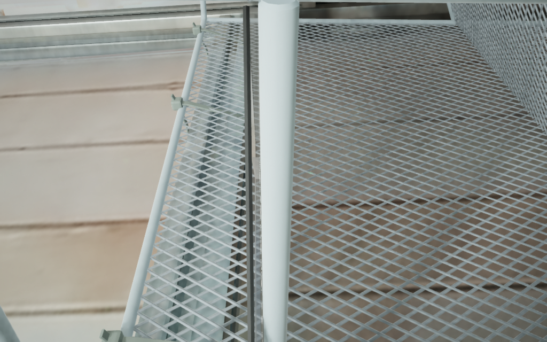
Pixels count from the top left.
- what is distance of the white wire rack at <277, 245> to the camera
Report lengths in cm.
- Depth: 6 cm.
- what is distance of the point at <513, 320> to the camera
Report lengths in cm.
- Depth: 15 cm.
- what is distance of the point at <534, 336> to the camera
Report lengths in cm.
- Depth: 14 cm.
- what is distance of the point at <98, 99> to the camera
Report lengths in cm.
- Depth: 35 cm.
